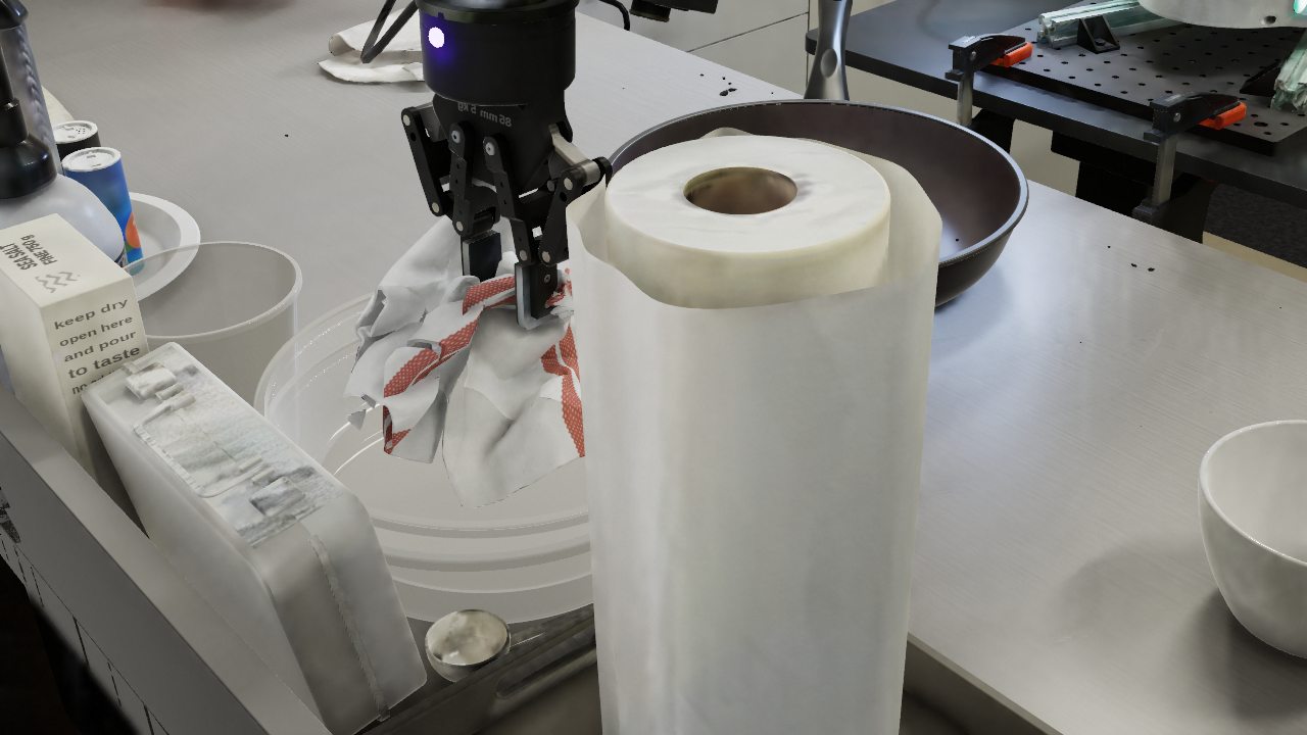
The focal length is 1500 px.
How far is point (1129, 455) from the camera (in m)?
0.895
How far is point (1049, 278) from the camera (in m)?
1.085
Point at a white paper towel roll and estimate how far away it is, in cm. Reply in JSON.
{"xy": [804, 476], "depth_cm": 52.3}
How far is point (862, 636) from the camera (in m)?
0.574
